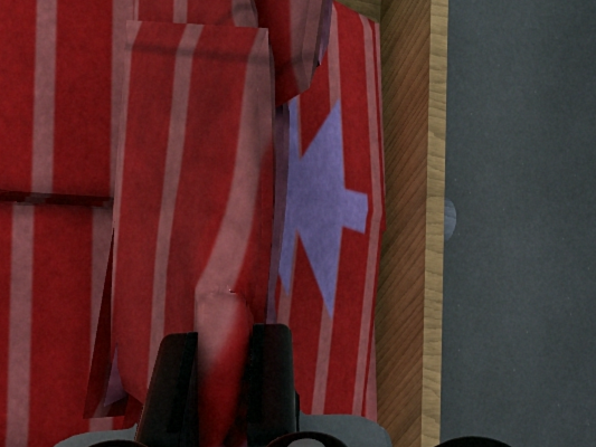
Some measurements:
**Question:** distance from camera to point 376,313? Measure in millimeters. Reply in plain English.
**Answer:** In this image, the depth of point 376,313 is roughly 362 mm.

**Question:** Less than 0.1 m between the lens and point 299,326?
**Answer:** nope

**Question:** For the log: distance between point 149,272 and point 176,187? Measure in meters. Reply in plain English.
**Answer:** Taking depth into account, point 149,272 and point 176,187 are 0.021 m apart.

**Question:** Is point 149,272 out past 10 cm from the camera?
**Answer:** yep

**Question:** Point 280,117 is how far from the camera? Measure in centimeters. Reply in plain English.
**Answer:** Point 280,117 has a depth from the camera of 18.0 cm.

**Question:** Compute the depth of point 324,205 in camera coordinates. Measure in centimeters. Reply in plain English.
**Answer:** The distance from the camera to point 324,205 is 32.2 cm.

